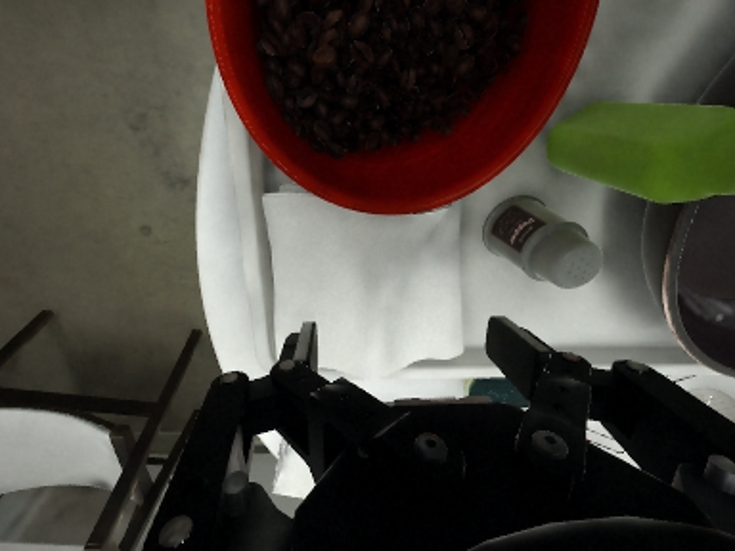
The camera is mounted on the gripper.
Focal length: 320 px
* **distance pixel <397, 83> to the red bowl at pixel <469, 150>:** 5.5 centimetres
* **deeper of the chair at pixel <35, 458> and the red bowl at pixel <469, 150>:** The chair
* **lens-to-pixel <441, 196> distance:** 17.1 centimetres
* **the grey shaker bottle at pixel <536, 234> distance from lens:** 19.6 centimetres
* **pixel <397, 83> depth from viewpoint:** 17.6 centimetres
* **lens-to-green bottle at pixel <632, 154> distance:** 16.0 centimetres
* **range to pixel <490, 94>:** 17.9 centimetres
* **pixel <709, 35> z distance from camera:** 20.2 centimetres
